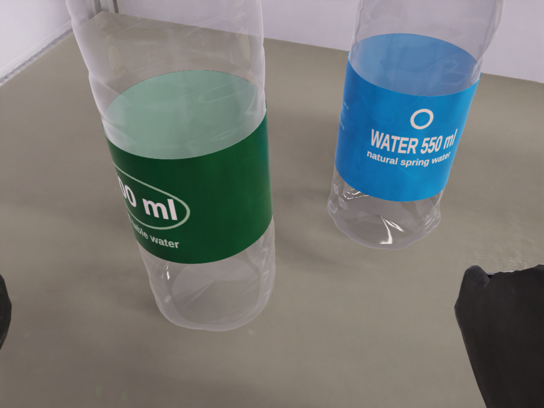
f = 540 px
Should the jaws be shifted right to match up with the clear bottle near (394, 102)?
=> Yes.
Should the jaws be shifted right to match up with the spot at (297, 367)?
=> Yes.
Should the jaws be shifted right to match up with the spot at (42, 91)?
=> No.
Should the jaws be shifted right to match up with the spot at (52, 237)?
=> No.
